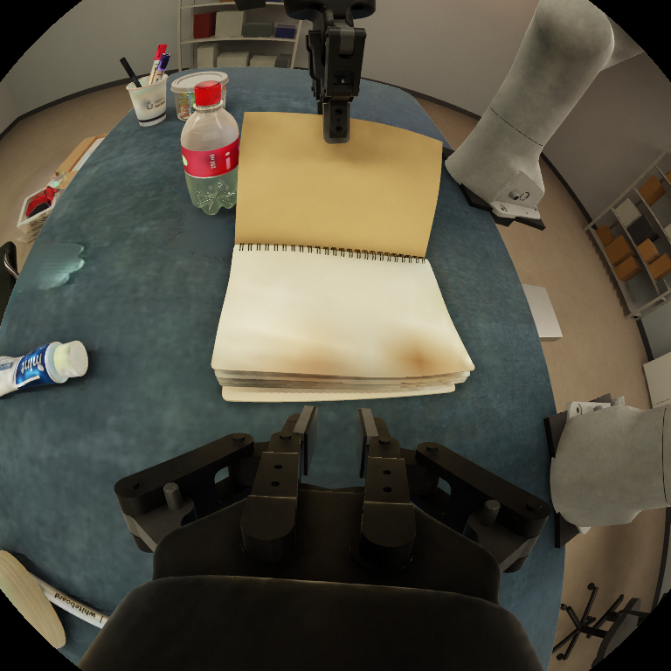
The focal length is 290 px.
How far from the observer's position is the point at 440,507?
3.61 inches

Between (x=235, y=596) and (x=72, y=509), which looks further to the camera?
(x=72, y=509)

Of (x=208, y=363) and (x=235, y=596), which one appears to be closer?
(x=235, y=596)

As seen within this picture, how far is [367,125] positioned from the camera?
0.738 feet

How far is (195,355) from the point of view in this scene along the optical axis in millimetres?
222

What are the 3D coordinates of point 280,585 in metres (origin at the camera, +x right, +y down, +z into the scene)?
(-0.006, 0.027, 0.023)

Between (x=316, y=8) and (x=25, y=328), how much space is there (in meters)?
0.400

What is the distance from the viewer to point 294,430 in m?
0.120

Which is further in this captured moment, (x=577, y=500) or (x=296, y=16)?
(x=577, y=500)

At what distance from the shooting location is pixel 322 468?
0.210m

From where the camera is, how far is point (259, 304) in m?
0.226

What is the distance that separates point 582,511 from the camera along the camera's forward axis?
197 millimetres

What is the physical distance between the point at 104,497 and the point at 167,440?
0.269ft

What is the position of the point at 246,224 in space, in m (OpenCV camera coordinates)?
(-0.084, -0.106, 0.253)

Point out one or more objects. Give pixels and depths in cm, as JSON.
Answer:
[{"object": "white paper cup", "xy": [152, 93], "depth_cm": 28.0}, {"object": "clear plastic bottle", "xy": [211, 188], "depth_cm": 23.8}, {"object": "spiral notebook", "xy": [339, 271], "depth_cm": 26.6}]

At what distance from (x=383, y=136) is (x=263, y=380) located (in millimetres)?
246

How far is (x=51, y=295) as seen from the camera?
0.663ft

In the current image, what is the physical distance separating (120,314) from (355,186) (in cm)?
25.3
